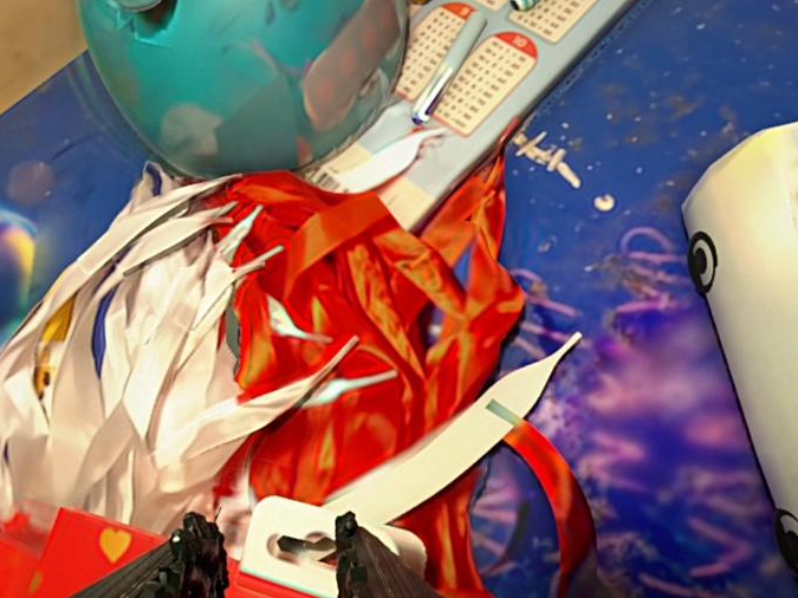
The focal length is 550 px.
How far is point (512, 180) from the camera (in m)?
0.253
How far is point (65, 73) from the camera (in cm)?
32.1
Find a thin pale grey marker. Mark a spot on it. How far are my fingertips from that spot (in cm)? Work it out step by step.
Where the fingertips would meet: at (279, 560), depth ≈ 8.7 cm
Thin pale grey marker: at (473, 30), depth ≈ 25.8 cm
Ahead = object depth − fingertip depth = 25.8 − 8.7 = 17.1 cm
Right of the fingertips ≈ 7.8 cm
Down from the fingertips ≈ -18.3 cm
Total distance = √(ahead² + right² + down²) = √(17.1² + 7.8² + (-18.3)²) = 26.2 cm
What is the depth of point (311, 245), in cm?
23.0
